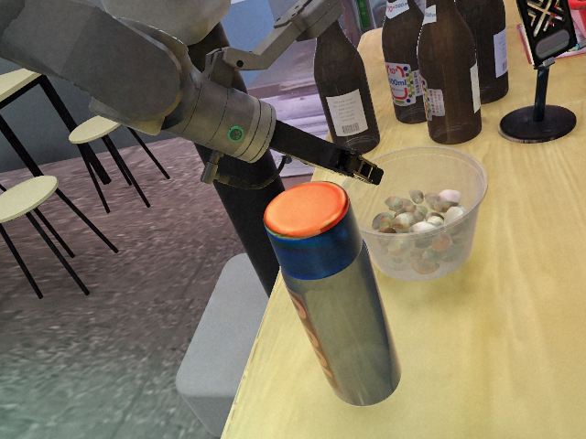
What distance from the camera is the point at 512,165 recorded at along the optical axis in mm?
616

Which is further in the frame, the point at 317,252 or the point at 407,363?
the point at 407,363

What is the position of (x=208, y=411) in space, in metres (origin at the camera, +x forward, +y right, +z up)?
(1.110, -0.197, -0.447)

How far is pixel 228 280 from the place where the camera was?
1.349 m

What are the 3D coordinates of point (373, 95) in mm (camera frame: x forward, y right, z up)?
(917, 154, 239)

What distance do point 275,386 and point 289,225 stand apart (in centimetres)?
21.5

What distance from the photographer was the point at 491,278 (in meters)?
0.481

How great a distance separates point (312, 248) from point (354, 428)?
0.611ft

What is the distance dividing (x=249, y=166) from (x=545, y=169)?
1.607 ft

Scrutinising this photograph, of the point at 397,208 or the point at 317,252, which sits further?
the point at 397,208

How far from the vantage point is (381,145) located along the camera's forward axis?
0.756 metres

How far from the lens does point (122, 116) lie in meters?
0.361

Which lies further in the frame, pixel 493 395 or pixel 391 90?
pixel 391 90

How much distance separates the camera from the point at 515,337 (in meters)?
0.421

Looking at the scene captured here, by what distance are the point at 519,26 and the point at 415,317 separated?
76.9 centimetres

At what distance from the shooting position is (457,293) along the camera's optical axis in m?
0.479

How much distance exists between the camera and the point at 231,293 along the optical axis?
1302 mm
